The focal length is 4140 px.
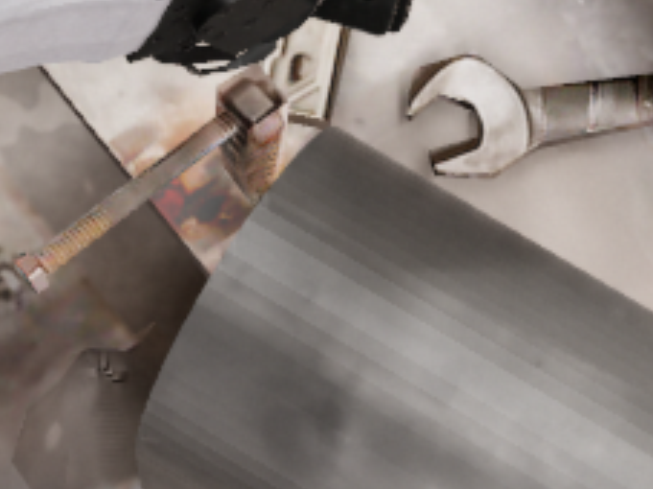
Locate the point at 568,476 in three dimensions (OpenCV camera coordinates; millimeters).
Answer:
(99, 95, 1699)

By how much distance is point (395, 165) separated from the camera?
1.784m

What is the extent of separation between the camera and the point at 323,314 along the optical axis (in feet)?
5.638

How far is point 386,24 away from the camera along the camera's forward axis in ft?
5.597

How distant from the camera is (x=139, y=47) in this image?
5.056 feet

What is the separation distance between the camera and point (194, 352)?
1729 mm

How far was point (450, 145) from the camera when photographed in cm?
189.1

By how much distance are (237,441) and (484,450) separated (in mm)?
108

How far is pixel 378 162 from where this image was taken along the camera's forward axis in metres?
1.775

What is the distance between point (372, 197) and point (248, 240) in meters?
0.059

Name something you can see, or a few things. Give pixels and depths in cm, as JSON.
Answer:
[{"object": "clamp bolt", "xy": [41, 268], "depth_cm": 179.9}, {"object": "open-end wrench", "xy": [573, 110], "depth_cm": 189.7}, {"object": "large grey block", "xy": [418, 404], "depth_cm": 170.9}]

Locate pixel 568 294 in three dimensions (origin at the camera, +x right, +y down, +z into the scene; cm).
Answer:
(10.2, 2.1, 174.4)

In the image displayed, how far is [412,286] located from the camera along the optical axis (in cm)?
172.4
